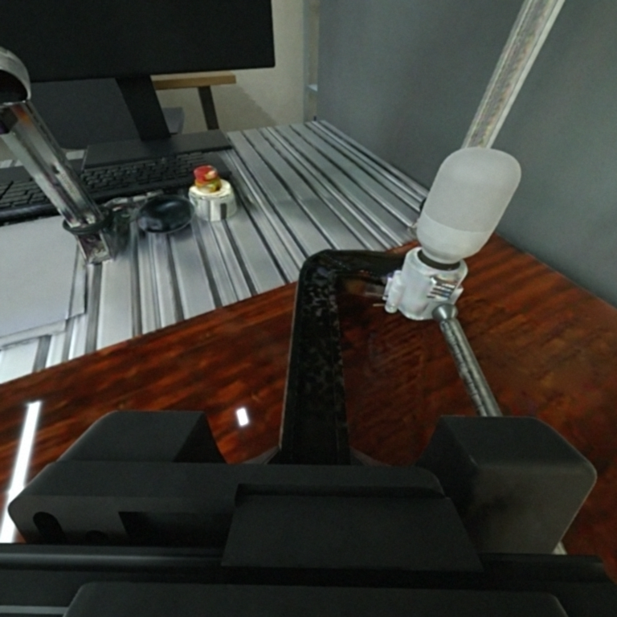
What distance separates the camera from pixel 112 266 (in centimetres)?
31.7

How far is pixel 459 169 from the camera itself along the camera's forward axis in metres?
0.15

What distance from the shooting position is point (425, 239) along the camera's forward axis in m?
0.18

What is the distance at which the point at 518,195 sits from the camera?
1.146ft

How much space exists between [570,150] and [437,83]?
0.729 feet

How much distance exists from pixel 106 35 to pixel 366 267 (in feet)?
1.89

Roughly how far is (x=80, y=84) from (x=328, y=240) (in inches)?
45.65

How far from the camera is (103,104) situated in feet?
3.06

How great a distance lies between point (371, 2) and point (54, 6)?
49.9cm

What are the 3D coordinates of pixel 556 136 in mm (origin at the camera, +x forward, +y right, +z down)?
(297, 280, -194)

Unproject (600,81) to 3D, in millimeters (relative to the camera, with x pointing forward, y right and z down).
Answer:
(255, 283, -220)

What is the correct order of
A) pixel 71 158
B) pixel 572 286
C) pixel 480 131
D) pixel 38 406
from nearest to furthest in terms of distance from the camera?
pixel 38 406
pixel 480 131
pixel 572 286
pixel 71 158

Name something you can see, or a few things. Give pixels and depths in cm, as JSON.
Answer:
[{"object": "bulb holder", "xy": [414, 286], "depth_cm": 20.8}, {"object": "white light bulb", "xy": [457, 215], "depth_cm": 16.1}, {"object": "pale rectangular sheet", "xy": [20, 339], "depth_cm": 24.7}, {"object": "emergency stop button", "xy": [211, 192], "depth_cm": 36.0}, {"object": "black mouse", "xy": [178, 207], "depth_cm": 33.9}]

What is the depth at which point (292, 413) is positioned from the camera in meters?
0.15

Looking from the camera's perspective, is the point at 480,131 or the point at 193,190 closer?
the point at 480,131

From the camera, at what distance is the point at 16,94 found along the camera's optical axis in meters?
0.19

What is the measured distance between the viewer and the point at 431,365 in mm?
238

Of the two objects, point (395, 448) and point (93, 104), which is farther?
point (93, 104)
